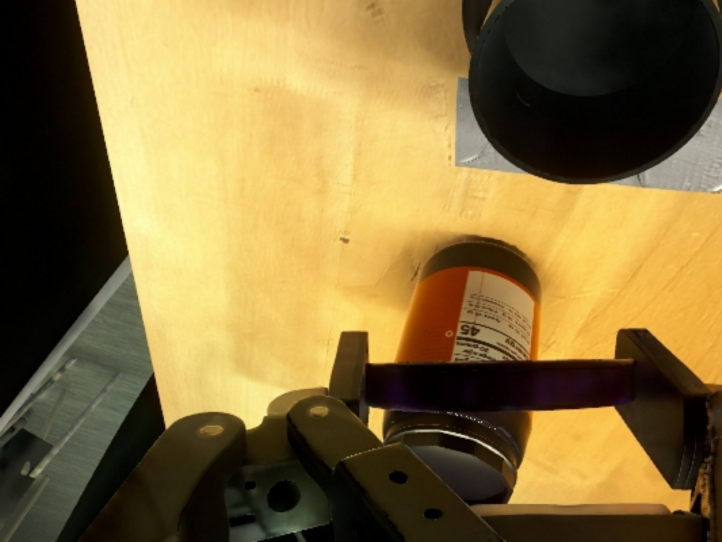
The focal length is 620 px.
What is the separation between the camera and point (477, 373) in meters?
0.120

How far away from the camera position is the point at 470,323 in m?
0.291

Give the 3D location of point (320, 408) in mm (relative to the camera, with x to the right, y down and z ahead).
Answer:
(-7, 25, 113)

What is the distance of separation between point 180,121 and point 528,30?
0.189 metres

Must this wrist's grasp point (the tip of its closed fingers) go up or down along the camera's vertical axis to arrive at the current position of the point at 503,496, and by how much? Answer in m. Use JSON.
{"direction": "down", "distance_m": 0.078}

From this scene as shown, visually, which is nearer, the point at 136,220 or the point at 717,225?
the point at 717,225

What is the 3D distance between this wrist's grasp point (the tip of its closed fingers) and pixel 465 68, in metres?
0.159

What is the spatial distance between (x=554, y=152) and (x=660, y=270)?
12.9 centimetres

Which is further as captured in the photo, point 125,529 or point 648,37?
point 648,37

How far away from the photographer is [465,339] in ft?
0.933

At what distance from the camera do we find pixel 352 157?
325mm

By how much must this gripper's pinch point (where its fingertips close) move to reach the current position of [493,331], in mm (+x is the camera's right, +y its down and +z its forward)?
(30, 5, 125)

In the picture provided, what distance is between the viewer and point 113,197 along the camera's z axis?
0.919 metres

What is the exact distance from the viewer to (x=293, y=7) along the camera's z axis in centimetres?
27.7

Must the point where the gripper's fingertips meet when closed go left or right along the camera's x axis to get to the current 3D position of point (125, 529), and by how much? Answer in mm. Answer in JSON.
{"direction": "left", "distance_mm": 65}

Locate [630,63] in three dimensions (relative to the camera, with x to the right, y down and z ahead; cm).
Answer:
(11.1, -8.6, 25.0)

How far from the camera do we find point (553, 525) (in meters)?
0.086

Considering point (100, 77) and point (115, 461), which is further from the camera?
point (115, 461)

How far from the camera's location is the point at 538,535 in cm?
8.4

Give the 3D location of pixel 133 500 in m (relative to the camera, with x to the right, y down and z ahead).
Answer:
(-0.033, 0.033, 0.090)

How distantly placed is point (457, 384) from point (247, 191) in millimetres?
263

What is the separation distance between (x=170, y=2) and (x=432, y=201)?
0.160 m

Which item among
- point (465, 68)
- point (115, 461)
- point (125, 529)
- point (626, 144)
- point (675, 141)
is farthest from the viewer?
point (115, 461)

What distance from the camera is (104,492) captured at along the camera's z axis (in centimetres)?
80.0

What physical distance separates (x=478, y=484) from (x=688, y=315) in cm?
15.9

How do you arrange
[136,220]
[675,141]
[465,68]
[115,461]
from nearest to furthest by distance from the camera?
[675,141]
[465,68]
[136,220]
[115,461]

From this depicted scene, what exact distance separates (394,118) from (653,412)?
0.669ft
